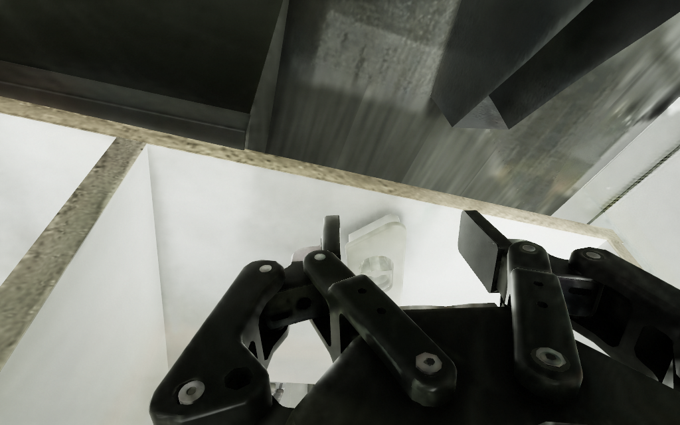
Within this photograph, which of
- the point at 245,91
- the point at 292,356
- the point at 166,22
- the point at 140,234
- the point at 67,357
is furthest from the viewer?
the point at 292,356

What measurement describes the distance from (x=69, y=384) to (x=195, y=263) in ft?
0.340

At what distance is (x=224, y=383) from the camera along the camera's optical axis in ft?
0.235

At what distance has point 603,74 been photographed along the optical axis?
0.709m

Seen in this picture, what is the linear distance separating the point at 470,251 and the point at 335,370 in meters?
0.098

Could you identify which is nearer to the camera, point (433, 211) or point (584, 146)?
point (433, 211)

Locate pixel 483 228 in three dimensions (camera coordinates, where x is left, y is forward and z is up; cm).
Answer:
(-6.0, 14.2, -0.7)

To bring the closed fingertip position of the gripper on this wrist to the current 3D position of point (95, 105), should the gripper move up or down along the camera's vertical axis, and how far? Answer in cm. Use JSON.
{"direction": "up", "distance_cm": 5.7}

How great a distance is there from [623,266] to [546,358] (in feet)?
0.203

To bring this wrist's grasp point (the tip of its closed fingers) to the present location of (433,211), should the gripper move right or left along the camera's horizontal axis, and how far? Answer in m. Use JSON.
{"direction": "right", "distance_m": 0.027}

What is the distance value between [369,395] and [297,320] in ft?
0.170

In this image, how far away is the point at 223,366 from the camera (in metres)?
0.076

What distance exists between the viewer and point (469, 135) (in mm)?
799

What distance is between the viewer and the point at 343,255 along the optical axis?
0.229m

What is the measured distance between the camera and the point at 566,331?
0.251 ft

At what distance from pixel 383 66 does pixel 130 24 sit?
534 mm

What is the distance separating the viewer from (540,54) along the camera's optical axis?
518 mm

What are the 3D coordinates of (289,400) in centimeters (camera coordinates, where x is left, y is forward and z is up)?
(16.7, 113.6, -62.9)

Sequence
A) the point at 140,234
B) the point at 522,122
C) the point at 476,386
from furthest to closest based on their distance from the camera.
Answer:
the point at 522,122, the point at 140,234, the point at 476,386

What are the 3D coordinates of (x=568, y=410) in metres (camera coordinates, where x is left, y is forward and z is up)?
(-0.044, 0.066, -0.038)

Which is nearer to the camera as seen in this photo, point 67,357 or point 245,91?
point 67,357

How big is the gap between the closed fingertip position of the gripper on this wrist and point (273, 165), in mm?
71

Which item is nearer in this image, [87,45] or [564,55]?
[87,45]

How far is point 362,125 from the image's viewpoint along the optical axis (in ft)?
2.524

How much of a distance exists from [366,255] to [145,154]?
0.128m

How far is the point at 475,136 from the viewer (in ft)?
2.633

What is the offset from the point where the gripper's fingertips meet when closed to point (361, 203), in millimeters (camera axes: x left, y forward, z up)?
(16, 26, 12)
